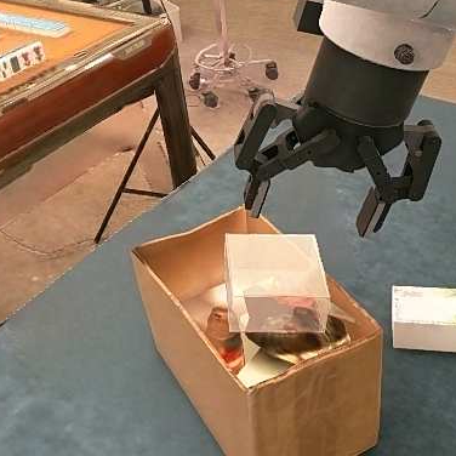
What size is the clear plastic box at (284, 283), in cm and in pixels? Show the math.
Real span ≈ 8.7 cm
Edges: (225, 283), (327, 283)
Apparent span = 327 - 225 = 102 px
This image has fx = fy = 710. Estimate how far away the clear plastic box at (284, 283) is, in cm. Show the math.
Distance = focal length * real span / apparent span = 710 * 8.7 / 102 = 60.6 cm
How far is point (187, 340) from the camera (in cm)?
65.8
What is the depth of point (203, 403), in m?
0.693
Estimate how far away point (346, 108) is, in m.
0.479
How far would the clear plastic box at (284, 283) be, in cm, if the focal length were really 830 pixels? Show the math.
Distance = focal length * real span / apparent span = 830 * 8.7 / 102 = 70.8 cm
